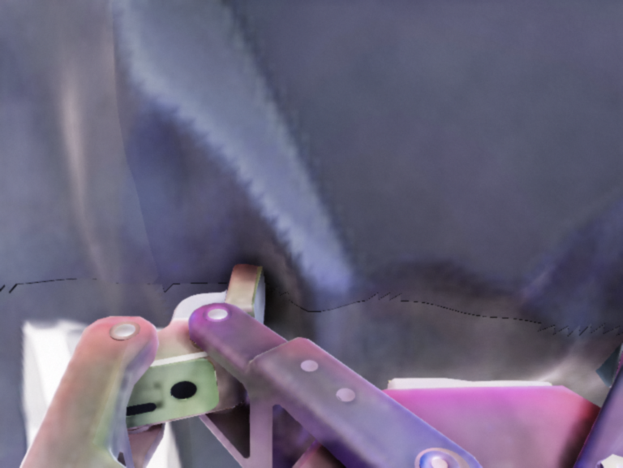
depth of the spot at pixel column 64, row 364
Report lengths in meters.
About 0.160 m from the camera.
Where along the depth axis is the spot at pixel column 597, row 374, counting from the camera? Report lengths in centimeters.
Approximately 14.1 cm.
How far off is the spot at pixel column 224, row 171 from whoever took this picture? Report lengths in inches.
About 4.8 in.
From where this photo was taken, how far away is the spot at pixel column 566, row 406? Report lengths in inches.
About 3.7 in from the camera.
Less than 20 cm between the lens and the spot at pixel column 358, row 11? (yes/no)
Yes
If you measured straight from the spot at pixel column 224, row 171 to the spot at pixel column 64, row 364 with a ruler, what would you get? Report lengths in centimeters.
Around 8.4 cm.
